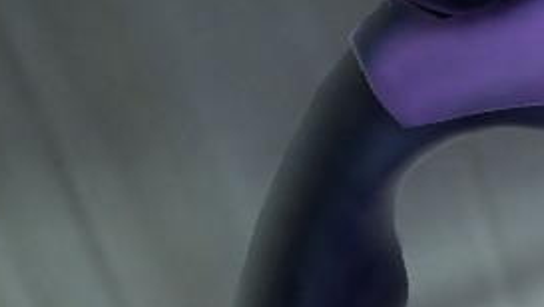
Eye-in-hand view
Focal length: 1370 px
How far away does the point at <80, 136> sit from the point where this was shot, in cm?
The camera is 22.0 cm from the point at <80, 136>.

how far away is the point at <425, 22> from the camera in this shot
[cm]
The point at <425, 22> sits about 10.7 cm away.

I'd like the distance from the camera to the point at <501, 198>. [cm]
Maybe 22.3 cm.

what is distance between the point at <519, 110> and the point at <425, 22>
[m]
~0.011 m

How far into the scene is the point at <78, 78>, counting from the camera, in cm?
It's roughly 21.6 cm from the lens.

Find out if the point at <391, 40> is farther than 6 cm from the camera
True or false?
true

